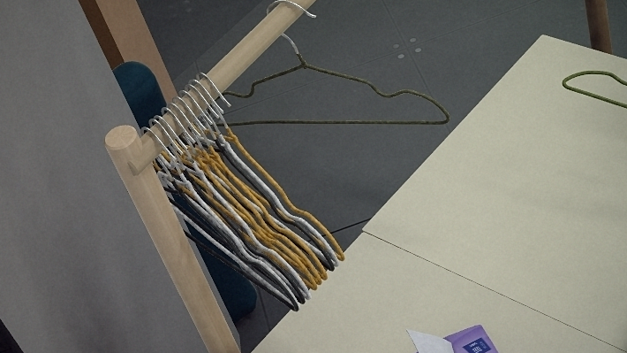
* **the mustard-yellow hanger seen at (313, 257) ↔ the white hanger seen at (267, 188) distance (m):** 0.1
* **pixel (444, 134) distance from viewpoint (m):** 2.7
* **camera range to the white hanger seen at (267, 188) (m):** 1.2
* **distance from camera to pixel (122, 49) (m):** 2.2
